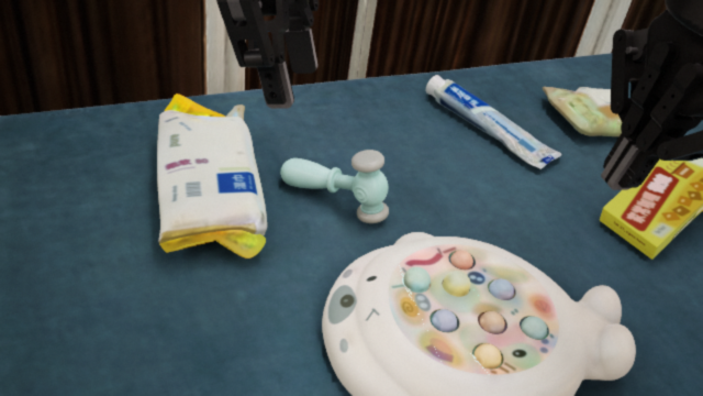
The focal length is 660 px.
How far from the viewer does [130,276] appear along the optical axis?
1.985 feet

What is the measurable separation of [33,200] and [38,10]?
53.3 cm

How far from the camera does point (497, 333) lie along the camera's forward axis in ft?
1.783

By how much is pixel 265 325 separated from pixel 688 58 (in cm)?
38.7

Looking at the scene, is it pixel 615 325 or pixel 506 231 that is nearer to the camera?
pixel 615 325

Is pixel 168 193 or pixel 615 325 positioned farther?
pixel 168 193

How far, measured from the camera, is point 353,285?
583mm

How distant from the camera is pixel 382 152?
80.0cm

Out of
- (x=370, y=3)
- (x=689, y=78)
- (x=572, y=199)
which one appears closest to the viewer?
(x=689, y=78)

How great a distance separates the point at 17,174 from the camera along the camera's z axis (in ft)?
2.267

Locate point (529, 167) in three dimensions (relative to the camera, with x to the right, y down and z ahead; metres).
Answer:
(0.220, -0.037, 0.813)

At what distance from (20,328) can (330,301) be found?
0.258 metres

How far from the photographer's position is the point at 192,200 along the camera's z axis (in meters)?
0.617

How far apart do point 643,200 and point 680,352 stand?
183mm

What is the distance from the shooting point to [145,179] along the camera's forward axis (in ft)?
2.326

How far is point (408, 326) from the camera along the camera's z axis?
1.759ft

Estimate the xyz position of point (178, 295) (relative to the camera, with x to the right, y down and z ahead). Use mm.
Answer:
(-156, 88, 595)
